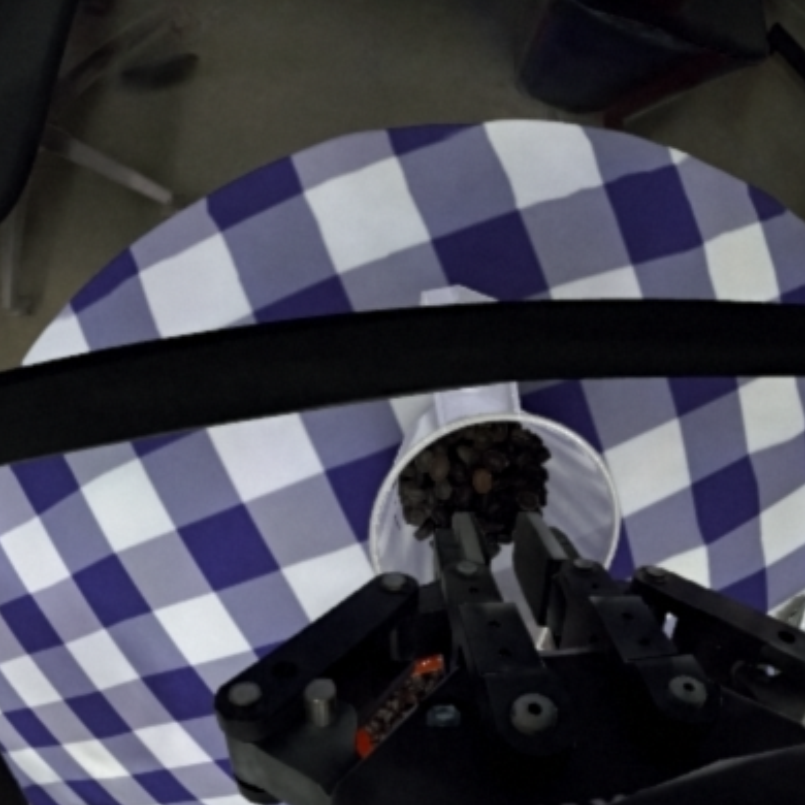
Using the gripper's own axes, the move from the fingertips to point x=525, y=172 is 27 mm right, 141 mm up and 78 mm forward.
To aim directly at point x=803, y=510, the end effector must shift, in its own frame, down.
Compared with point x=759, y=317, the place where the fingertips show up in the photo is lower.
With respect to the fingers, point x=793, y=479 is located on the right.
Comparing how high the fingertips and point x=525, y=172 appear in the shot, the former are lower.
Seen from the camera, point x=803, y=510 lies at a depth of 262 mm.
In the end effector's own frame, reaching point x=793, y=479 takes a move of 206 mm right, 11 mm down and 79 mm forward.
